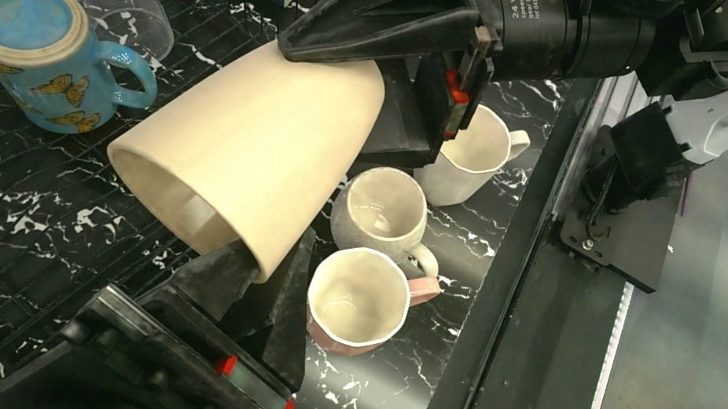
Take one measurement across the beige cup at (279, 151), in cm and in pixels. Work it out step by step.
Physical size ≈ 6.9 cm
Endpoints: (193, 86), (333, 192)
Size in pixels = √((333 - 193)² + (192 - 86)²) = 176 px
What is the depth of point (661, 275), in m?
0.625
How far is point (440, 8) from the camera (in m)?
0.223
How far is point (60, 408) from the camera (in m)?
0.148
